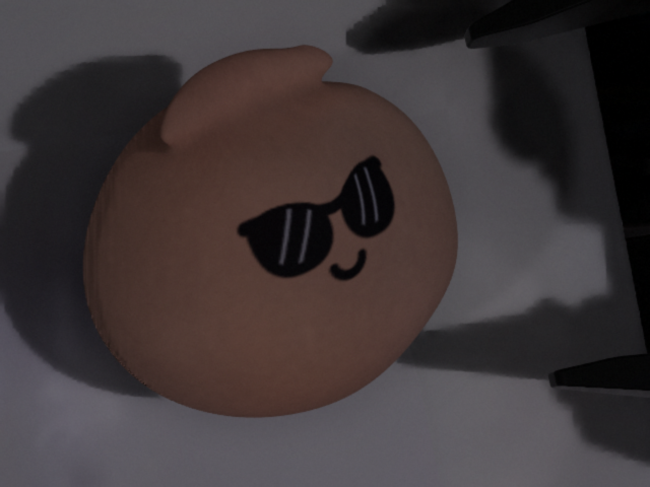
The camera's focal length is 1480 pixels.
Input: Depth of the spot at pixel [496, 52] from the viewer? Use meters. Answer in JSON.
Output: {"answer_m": 0.433}
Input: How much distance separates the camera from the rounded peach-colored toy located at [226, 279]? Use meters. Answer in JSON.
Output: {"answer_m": 0.325}
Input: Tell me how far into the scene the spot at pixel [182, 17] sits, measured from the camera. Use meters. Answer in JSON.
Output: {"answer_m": 0.403}
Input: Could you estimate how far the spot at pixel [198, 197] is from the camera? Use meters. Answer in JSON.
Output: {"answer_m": 0.326}
